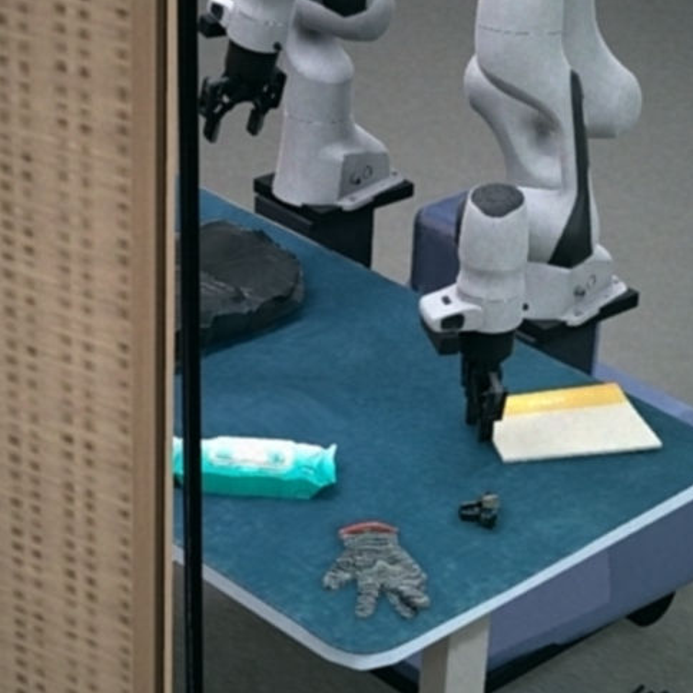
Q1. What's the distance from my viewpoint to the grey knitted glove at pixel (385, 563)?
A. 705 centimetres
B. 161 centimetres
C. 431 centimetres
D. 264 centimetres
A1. D.

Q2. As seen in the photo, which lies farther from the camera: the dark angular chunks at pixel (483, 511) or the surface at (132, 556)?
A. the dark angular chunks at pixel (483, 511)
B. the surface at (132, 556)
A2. A.

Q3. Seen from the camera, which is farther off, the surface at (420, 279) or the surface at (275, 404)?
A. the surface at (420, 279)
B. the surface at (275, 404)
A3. A.

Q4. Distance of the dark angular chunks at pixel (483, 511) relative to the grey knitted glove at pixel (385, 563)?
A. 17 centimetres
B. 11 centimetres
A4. A.

